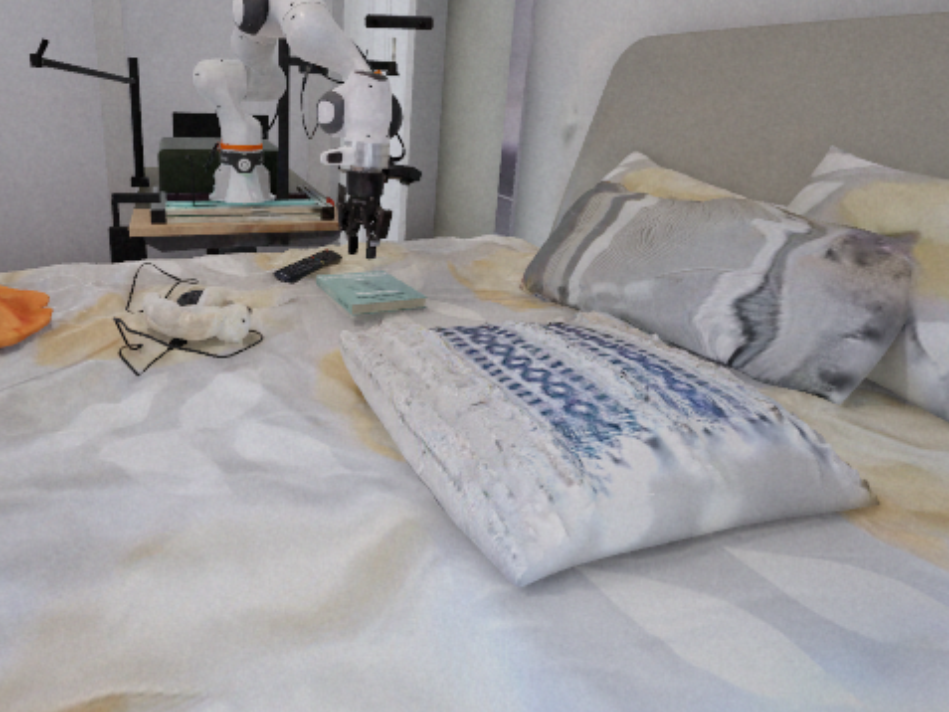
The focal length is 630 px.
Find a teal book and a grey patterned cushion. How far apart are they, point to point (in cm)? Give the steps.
Teal book: at (359, 295), depth ≈ 123.3 cm
Grey patterned cushion: at (794, 333), depth ≈ 98.8 cm
Difference in the image plane ≈ 70.4 cm
Depth difference = 123.3 - 98.8 = 24.5 cm
Distance = √(difference in the image plane² + depth difference²) = √(70.4² + 24.5²) = 74.5 cm
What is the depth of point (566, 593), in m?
0.53
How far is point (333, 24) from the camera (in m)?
1.33
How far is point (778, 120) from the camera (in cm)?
145.8
